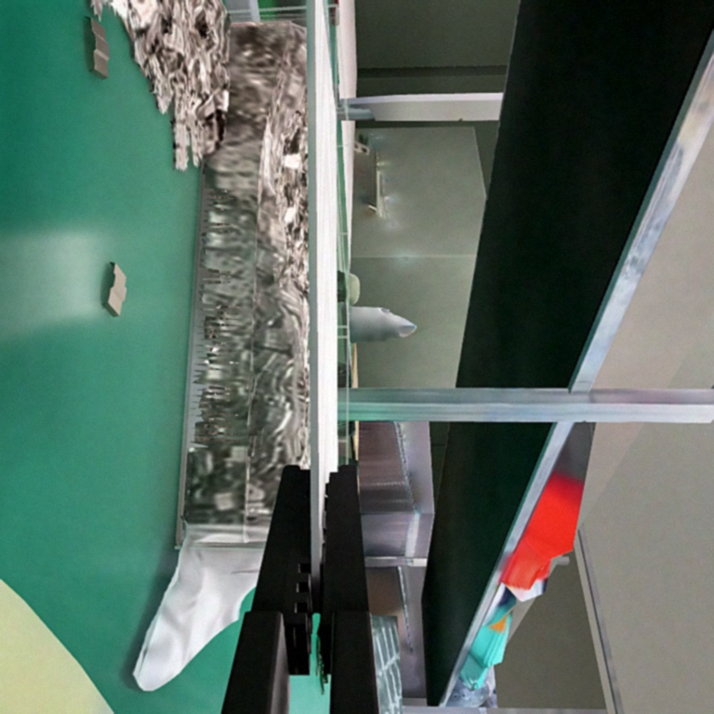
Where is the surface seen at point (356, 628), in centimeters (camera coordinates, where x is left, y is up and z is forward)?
(0.0, -4.3, 9.8)

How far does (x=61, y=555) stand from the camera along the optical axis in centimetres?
19.1

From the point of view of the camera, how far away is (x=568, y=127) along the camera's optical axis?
0.764 m

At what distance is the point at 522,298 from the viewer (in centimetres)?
100.8

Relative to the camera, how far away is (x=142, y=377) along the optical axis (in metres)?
0.257

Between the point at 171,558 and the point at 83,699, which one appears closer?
the point at 83,699

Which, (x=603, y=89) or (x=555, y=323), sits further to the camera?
(x=555, y=323)

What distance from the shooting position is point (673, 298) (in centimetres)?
107.7

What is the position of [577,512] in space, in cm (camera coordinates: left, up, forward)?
(-41.5, -29.3, 117.3)

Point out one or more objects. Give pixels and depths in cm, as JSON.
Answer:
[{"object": "white cloth", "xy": [192, 586], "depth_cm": 29.0}]

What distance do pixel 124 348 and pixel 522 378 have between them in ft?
2.826

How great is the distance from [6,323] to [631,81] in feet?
1.946

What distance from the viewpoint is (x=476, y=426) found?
148.4 cm

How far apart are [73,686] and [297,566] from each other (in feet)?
0.438

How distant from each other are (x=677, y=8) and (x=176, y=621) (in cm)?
55.5

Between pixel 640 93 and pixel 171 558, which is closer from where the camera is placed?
pixel 171 558

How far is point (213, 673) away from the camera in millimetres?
364

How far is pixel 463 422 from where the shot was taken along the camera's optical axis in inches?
66.96
